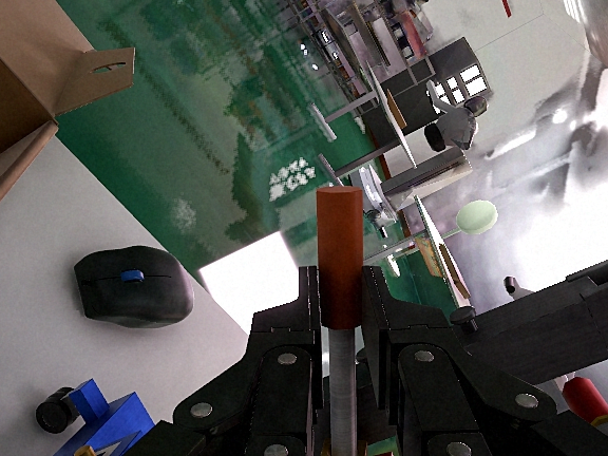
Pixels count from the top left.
pixel [254, 316]-to-orange-brown handled rod at pixel [338, 281] depth gap:
2cm
the orange-brown handled rod at pixel [338, 281] to the black computer mouse at pixel [105, 286] straight line:
24cm
more remote of pixel [33, 366] and the black computer mouse at pixel [105, 286]:
the black computer mouse at pixel [105, 286]
estimated 3D distance, pixel [380, 338] to pixel [254, 316]:
3cm
pixel [295, 394] camera distance:
11cm
pixel [155, 291]–pixel [33, 366] distance:
9cm
closest between pixel [137, 325] and pixel [415, 317]:
pixel [415, 317]
pixel [380, 338] camera distance:
13cm
